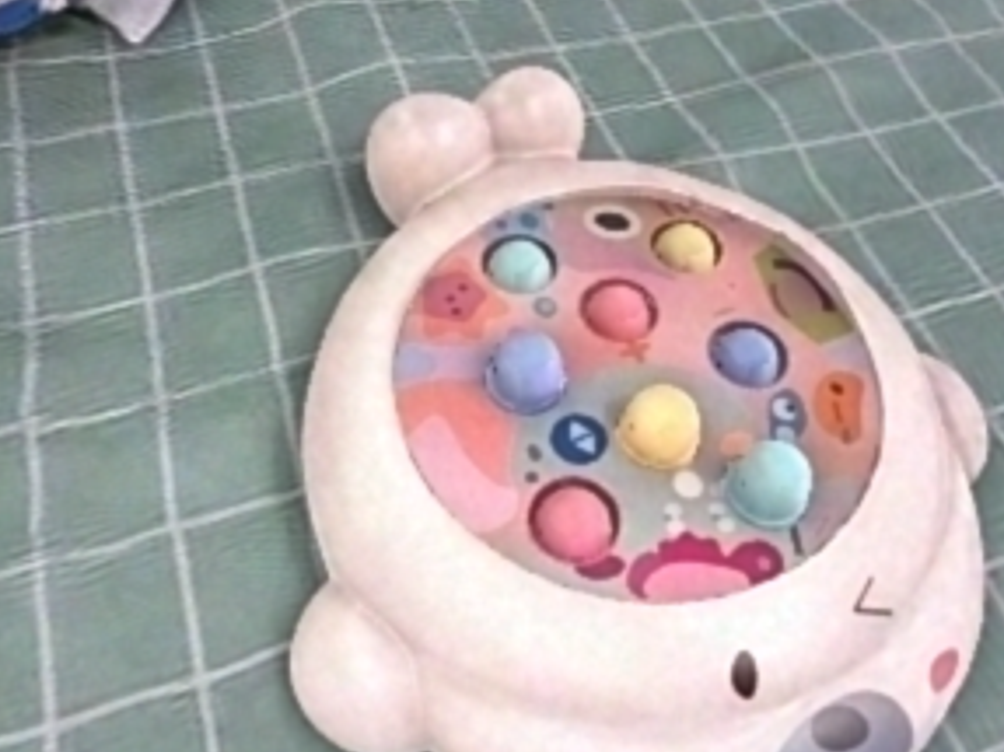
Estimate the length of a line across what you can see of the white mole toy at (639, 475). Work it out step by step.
Real size ≈ 19.6 cm
Endpoints: (308, 396), (982, 558)
Size in the image = √((982 − 308)² + (558 − 396)²) = 693 px
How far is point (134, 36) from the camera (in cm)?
39.6
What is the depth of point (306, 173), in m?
0.354
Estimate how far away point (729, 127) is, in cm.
39.3
